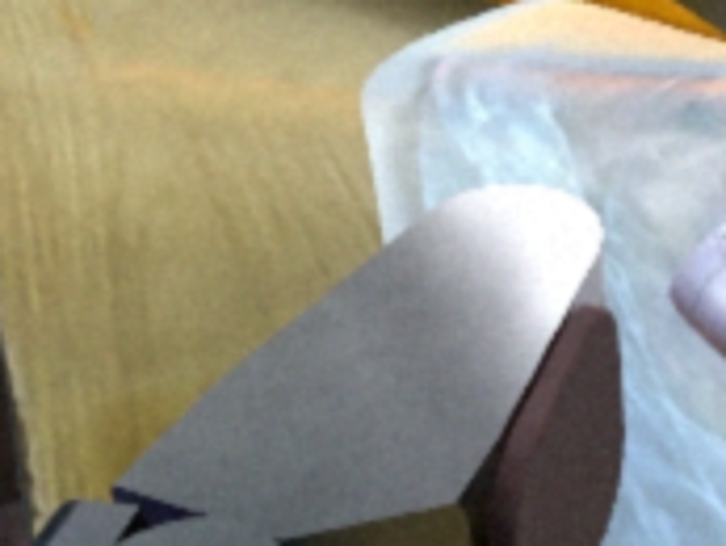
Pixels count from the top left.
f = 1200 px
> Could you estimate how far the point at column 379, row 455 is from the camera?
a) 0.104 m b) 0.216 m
a
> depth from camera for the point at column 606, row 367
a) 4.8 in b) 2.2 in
a
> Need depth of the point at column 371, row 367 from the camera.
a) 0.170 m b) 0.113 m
b
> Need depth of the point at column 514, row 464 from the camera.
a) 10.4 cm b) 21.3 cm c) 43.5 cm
a
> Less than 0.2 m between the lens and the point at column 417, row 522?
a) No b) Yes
b
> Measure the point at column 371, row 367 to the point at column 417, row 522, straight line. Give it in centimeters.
1.9 cm
